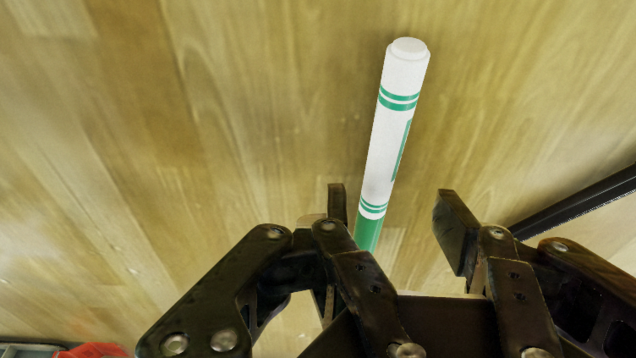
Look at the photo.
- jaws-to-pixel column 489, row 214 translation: 2.5 inches right / 0.8 inches down / 1.1 inches forward
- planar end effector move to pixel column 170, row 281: 5.8 inches left / 4.1 inches down
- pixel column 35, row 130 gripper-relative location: 6.4 inches left / 1.3 inches up / 0.2 inches forward
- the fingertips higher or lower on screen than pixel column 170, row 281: higher
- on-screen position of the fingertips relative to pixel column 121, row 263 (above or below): above
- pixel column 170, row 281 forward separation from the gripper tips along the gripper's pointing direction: 2.7 inches
